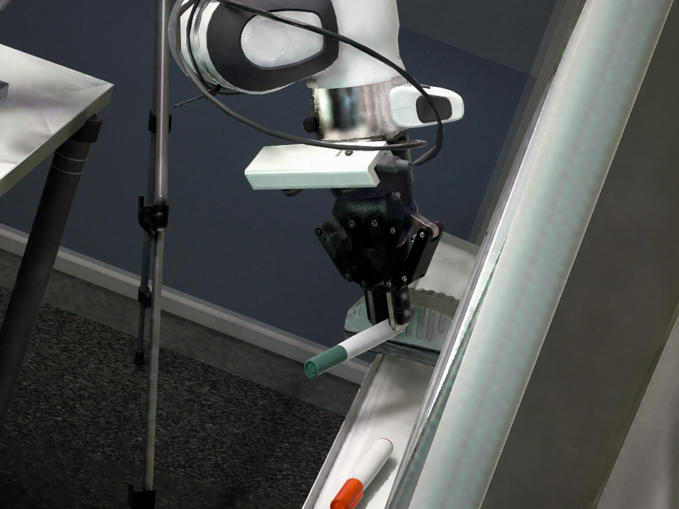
From where the picture was taken, the point at (x=334, y=390) is about 3.20 m away.
The camera depth at the point at (x=67, y=387) is 2.89 m.
In camera coordinates, the point at (x=133, y=342) has a depth of 3.12 m.
The depth of the point at (x=402, y=407) is 1.62 m.
From the look of it, the point at (x=670, y=122) is 2.62 m from the camera.
Straight-line distance, the point at (x=670, y=122) to the point at (x=661, y=104): 0.03 m.
